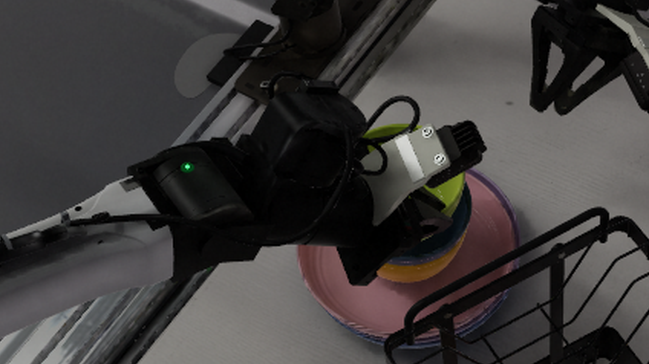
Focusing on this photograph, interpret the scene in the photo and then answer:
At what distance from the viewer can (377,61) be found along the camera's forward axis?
137.4 cm

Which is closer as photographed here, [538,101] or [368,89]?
[538,101]

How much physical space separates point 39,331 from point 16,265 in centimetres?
38.9

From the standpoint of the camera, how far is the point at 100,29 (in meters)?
1.414

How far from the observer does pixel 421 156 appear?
3.106ft

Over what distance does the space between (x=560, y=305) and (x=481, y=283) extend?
18.2 cm

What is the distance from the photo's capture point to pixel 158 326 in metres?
1.204

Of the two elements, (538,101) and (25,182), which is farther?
(25,182)

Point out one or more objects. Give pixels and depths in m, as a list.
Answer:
- yellow orange bowl (397, 274): 1.108 m
- purple plate (492, 184): 1.182 m

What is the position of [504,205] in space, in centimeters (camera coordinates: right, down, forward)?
(16.7, 2.2, 117.4)

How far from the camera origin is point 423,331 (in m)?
0.878

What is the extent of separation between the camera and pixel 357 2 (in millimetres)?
1366

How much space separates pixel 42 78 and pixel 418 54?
0.409m

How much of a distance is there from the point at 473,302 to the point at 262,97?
48.6 centimetres

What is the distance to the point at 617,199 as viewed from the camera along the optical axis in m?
1.206

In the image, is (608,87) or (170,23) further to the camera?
(170,23)

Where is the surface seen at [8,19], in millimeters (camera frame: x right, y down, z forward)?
(-357, -184, 1440)

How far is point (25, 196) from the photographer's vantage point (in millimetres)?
1291
